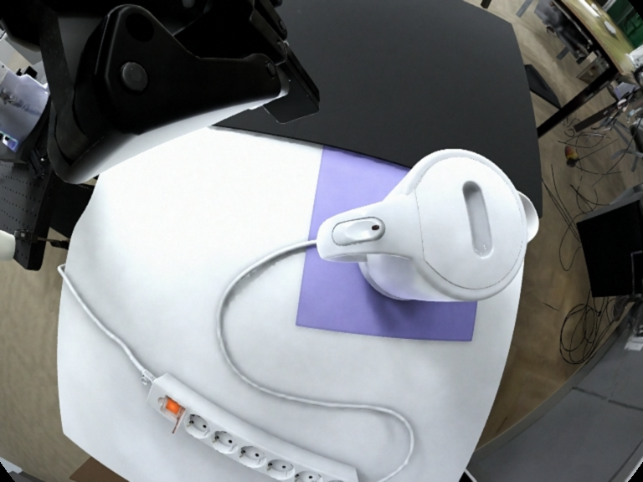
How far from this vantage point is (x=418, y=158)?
366mm

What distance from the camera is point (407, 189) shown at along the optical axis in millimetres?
184

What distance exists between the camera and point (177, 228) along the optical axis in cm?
36.0

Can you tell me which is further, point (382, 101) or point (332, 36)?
point (332, 36)

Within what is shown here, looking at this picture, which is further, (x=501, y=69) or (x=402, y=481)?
(x=501, y=69)

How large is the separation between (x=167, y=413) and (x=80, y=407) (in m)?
0.273

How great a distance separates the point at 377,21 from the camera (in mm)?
420

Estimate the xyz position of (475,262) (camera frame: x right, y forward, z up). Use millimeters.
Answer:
(111, 172, -15)

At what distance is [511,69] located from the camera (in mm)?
410

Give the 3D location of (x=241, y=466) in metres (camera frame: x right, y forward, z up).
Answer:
(-0.125, 0.302, -0.352)

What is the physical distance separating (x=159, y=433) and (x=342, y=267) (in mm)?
411

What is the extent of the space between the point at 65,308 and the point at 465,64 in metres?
0.917

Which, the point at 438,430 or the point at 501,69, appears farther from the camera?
the point at 501,69

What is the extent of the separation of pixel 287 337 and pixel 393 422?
20.2 cm

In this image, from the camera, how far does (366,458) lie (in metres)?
0.307

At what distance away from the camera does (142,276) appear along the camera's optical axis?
1.142 ft

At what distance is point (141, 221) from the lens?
36.2cm
